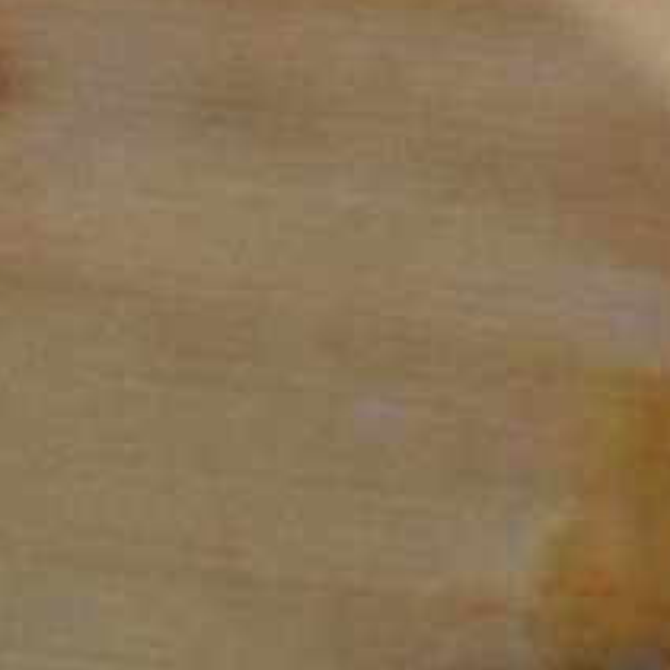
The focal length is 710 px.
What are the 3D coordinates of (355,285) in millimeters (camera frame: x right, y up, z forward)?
(5, 7, 114)

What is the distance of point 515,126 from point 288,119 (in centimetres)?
3.6

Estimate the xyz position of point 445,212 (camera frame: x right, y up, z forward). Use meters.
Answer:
(0.019, 0.018, 0.113)

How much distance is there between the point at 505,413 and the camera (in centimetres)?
10.4

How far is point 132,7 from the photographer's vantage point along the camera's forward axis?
0.133 m

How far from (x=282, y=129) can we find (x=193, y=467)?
0.179 ft

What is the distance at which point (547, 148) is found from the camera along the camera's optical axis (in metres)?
0.111

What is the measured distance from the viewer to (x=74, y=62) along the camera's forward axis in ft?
0.437

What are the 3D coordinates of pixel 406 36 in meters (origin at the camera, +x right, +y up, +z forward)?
(0.014, 0.047, 0.121)

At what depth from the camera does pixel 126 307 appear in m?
0.122

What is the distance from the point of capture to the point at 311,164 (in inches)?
4.73

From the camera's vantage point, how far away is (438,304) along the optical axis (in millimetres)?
110

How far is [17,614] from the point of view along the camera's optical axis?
0.379 ft

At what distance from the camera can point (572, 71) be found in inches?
4.45
